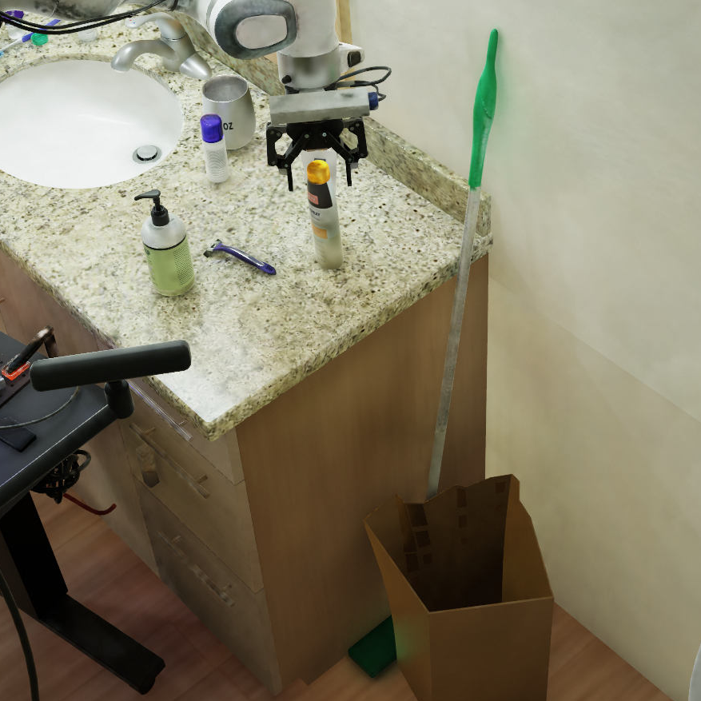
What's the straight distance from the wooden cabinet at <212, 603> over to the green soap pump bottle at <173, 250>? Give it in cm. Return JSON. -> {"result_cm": 77}
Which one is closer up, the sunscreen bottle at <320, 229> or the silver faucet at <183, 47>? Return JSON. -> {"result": "sunscreen bottle"}
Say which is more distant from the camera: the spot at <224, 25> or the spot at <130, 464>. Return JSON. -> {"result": "spot at <130, 464>"}
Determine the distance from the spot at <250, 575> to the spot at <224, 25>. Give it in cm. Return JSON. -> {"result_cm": 91}
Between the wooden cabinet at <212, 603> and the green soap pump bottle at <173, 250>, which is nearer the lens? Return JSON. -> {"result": "green soap pump bottle"}
